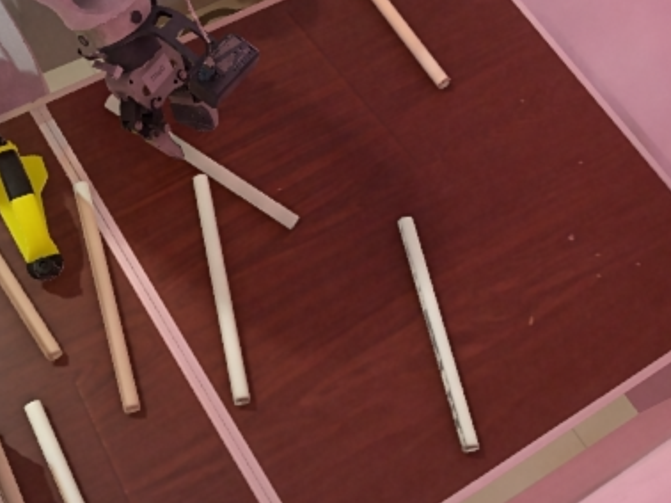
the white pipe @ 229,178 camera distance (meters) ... 0.96
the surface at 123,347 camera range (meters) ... 0.86
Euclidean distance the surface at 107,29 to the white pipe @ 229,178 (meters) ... 0.21
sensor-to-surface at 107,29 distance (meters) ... 0.81
